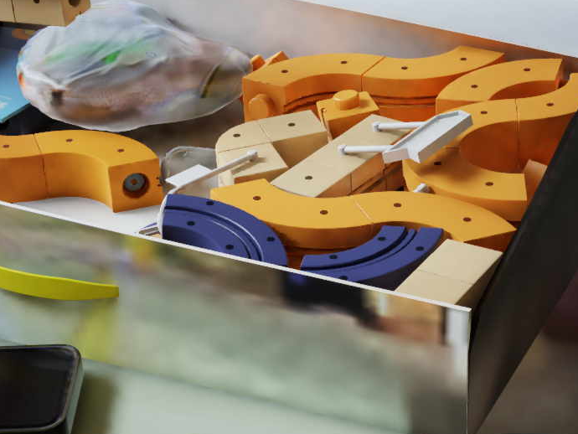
1. which is deeper the surface at <517, 200> or the surface at <45, 170>
Format: JSON
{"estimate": "surface at <45, 170>"}
2. How far is the box @ <71, 265> from where the picture was taken? Use m. Format: JSON
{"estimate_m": 0.876}
3. The surface at <94, 202> vs the surface at <381, 375>: is the first one farther from the camera? Format: JSON
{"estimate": true}
4. What depth does the camera see the surface at <503, 82> at? Use m. Format: JSON
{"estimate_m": 1.025}
5. Please report the distance between the lens and the surface at <291, 105>. Use m. Format: JSON
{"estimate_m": 1.051}
